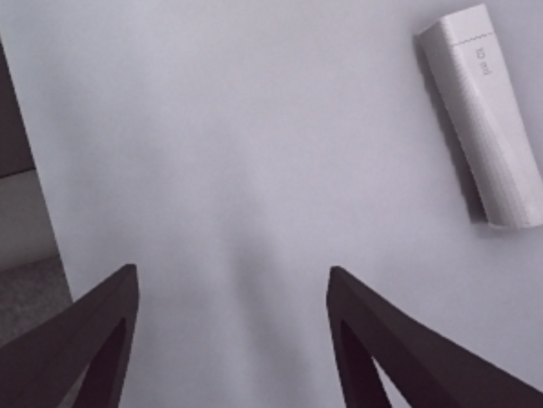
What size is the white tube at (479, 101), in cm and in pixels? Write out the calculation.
Real size ≈ 6.1 cm
Endpoints: (450, 14), (500, 163)
Size in the image = √((500 − 450)² + (163 − 14)²) = 157 px
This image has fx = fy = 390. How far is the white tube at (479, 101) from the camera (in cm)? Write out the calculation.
Distance from the camera = focal length × real size ÷ size in the image = 390 × 6.1 ÷ 157 = 15.2 cm
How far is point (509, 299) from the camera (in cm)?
16.7
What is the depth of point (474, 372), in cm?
6.1
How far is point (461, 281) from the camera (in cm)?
16.7
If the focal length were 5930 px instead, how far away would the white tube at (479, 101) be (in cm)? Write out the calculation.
Distance from the camera = focal length × real size ÷ size in the image = 5930 × 6.1 ÷ 157 = 230.4 cm
